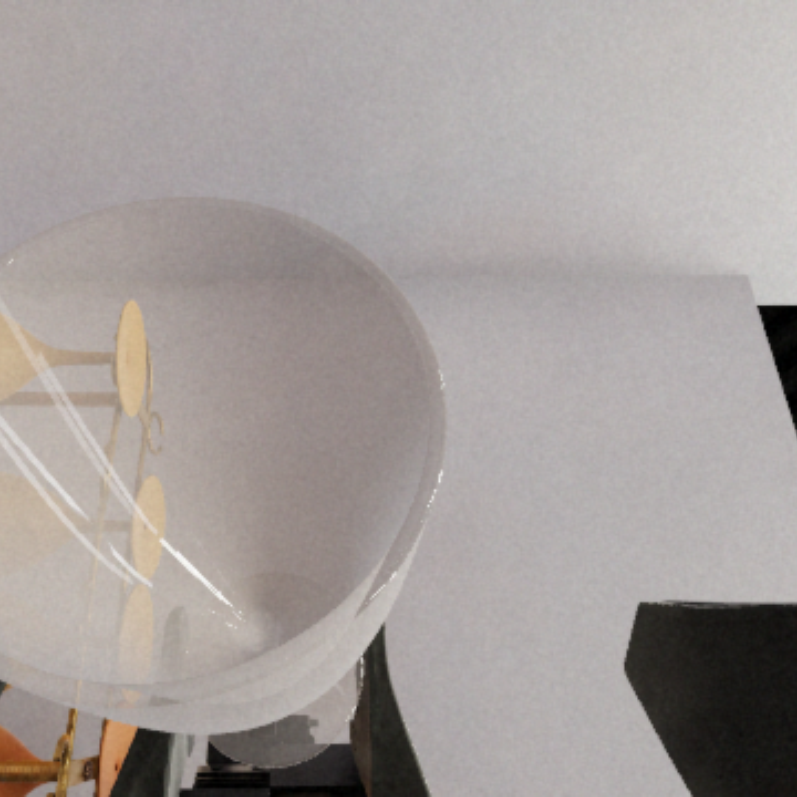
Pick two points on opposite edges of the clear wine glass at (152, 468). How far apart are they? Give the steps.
True size ≈ 5.4 cm
Opposite edges: (68, 706), (248, 201)
Size in the image = √((248 − 68)² + (706 − 201)²) = 536 px
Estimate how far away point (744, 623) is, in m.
0.06
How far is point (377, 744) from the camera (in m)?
0.23
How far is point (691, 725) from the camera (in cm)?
6.8
